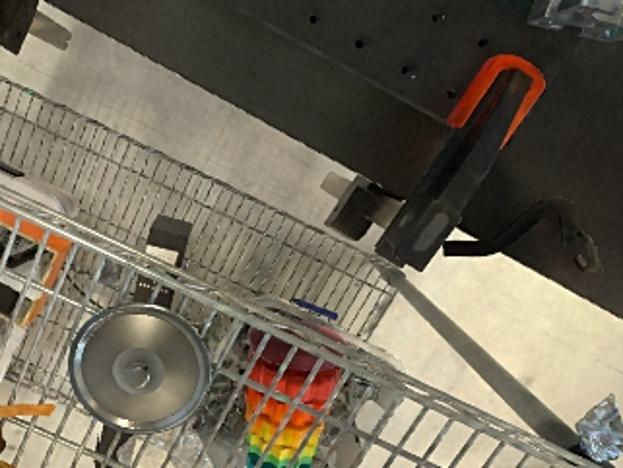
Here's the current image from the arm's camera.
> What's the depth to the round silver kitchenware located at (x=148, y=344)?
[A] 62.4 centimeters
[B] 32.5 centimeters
[B] 32.5 centimeters
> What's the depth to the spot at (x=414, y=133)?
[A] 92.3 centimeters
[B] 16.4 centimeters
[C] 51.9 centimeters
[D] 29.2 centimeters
[D] 29.2 centimeters
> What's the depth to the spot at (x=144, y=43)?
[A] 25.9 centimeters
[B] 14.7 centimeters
[A] 25.9 centimeters
